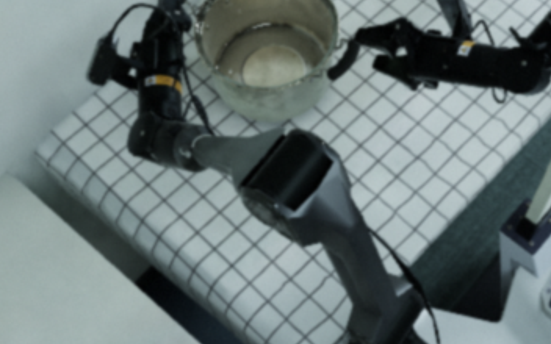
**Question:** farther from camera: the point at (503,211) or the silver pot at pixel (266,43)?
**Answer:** point at (503,211)

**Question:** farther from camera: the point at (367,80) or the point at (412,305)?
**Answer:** point at (367,80)

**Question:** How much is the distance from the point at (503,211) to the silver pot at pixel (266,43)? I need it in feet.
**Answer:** 3.0

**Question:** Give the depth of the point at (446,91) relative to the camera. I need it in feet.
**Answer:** 4.4

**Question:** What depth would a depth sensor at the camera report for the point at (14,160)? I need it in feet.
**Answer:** 4.4

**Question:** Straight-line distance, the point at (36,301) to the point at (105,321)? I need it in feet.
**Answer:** 0.4

